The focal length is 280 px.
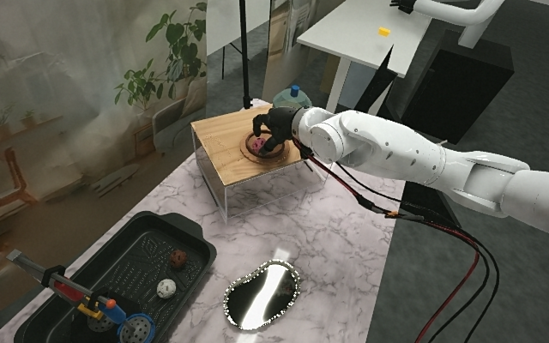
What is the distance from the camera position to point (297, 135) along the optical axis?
0.575 metres

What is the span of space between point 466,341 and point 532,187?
14.50 inches

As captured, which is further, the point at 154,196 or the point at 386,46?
the point at 386,46

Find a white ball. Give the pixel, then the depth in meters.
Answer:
(162,289), 0.627 meters

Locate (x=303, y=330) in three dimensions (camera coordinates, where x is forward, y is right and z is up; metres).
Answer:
(0.641, 0.066, -0.366)

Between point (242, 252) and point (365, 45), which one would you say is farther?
point (365, 45)

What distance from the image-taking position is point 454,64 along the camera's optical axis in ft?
6.613

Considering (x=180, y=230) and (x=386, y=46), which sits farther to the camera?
(x=386, y=46)

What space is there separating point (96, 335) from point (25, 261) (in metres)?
0.296

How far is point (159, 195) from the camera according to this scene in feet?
2.765

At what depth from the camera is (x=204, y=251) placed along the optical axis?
0.718 metres

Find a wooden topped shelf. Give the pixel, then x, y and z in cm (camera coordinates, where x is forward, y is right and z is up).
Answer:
(259,189), at (86.5, -4.7, -5.5)

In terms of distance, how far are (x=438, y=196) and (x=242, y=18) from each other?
4.788ft

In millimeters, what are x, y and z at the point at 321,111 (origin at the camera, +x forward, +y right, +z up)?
(569, 96, 124)

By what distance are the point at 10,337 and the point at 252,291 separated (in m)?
0.504

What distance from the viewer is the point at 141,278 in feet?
2.215

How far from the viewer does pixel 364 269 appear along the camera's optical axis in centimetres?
75.6

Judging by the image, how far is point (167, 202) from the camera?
828 millimetres

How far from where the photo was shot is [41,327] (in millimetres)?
570
